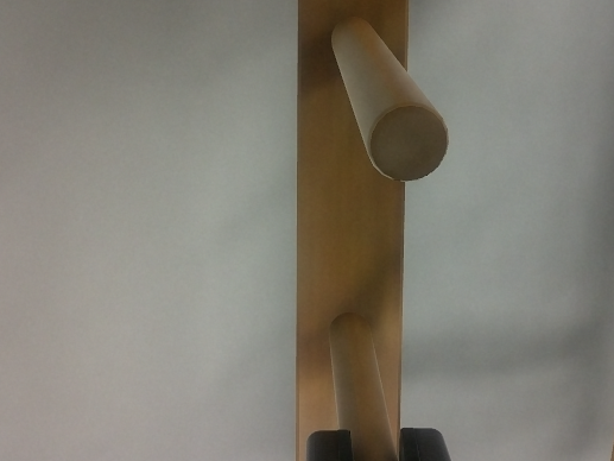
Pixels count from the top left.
what depth is the spot at pixel (482,61) at
[1] 262mm [2] 487mm
Answer: 1
what depth is the spot at pixel (221,136) at
[1] 113mm [2] 274mm [3] 176mm [4] 73mm
Answer: 2
what depth is the spot at pixel (413,49) at
[1] 545mm [2] 262mm
Answer: 2
what depth is the spot at pixel (556,321) at
[1] 293mm [2] 425mm
Answer: 1
what depth is the spot at pixel (19,326) at
[1] 187mm [2] 301mm
Answer: 2
what depth is the spot at pixel (297,452) at
[1] 240mm [2] 163mm [3] 111mm [4] 75mm
Answer: 2
